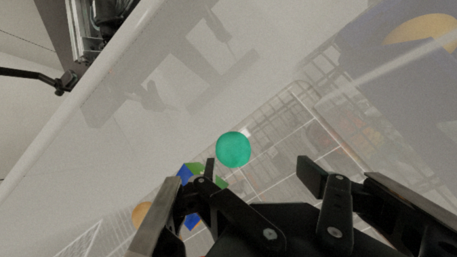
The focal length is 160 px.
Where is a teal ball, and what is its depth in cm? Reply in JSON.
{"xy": [236, 146], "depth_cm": 25.8}
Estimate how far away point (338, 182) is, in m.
0.101
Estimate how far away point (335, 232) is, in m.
0.062
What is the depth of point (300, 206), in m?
0.086
